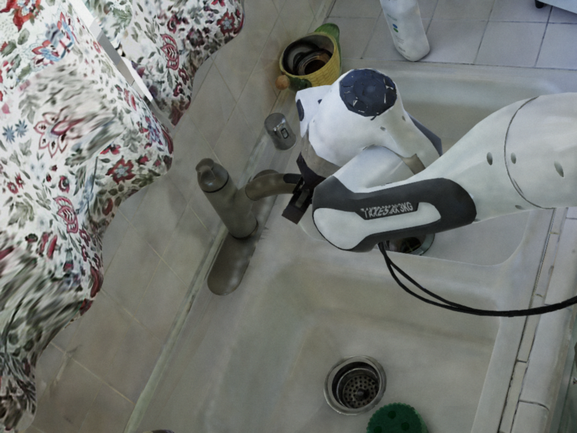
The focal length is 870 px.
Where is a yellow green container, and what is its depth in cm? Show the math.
Location: (319, 36)
Endpoints: (280, 67), (341, 50)
Size in the image = sqrt((341 - 280)^2 + (67 - 50)^2) = 63 px
Real size: about 12.1 cm
Distance from the camera = focal length * real size / size in the image = 870 * 12.1 / 63 = 167.1 cm
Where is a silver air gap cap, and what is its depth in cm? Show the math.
Location: (275, 124)
Endpoints: (271, 114), (289, 150)
Size in the image = sqrt((289 - 271)^2 + (150 - 114)^2) = 40 px
Real size: about 7.8 cm
Distance from the camera = focal length * real size / size in the image = 870 * 7.8 / 40 = 169.7 cm
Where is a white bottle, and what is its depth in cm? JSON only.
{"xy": [411, 30], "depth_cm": 160.5}
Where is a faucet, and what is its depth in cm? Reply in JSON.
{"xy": [241, 218], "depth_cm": 148.9}
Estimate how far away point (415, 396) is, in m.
1.509
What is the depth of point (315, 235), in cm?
165.3
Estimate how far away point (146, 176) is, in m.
1.246
